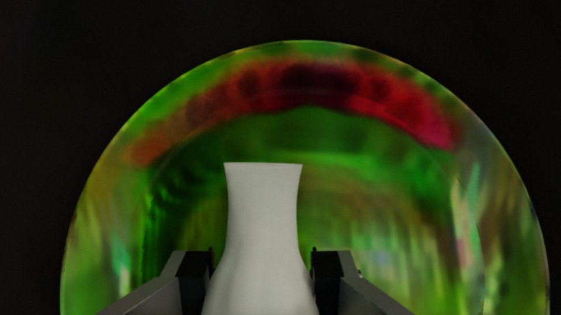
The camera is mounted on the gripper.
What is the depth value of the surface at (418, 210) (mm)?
Close to 145 mm.
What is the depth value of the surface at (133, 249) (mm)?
Close to 140 mm.
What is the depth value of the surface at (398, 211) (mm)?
Close to 145 mm.
